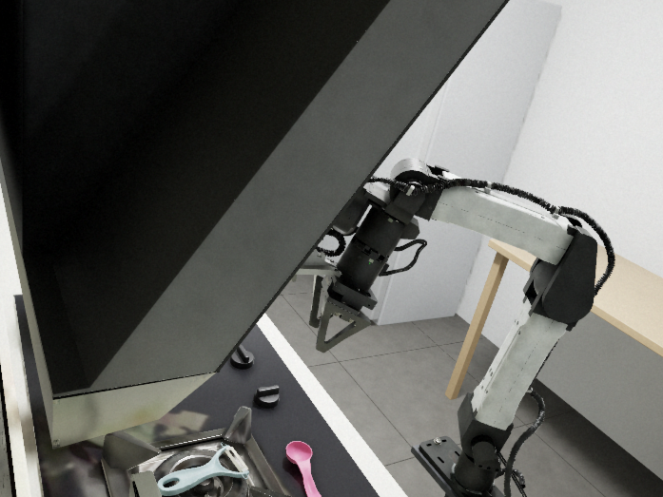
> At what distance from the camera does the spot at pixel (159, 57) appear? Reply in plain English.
The range from the camera to the spot at pixel (159, 57) is 20.8 inches.
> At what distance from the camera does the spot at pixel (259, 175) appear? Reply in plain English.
The range from the camera to the spot at pixel (259, 175) is 15.6 inches.
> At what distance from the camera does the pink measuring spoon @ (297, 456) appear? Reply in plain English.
The range from the camera to the pink measuring spoon @ (297, 456) is 36.3 inches.
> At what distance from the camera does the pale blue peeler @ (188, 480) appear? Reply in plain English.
The range from the camera to the pale blue peeler @ (188, 480) is 30.9 inches.
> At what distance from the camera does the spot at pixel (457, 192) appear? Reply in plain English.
The range from the camera to the spot at pixel (457, 192) is 29.0 inches.
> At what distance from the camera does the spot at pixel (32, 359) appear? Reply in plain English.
The range from the camera to the spot at pixel (32, 359) is 39.4 inches.
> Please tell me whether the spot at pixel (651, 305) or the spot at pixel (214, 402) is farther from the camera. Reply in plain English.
Ranking the spot at pixel (651, 305) and the spot at pixel (214, 402) by depth, the farther comes out as the spot at pixel (651, 305).
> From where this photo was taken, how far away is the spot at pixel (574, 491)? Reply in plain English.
The range from the camera to the spot at pixel (574, 491) is 85.8 inches.
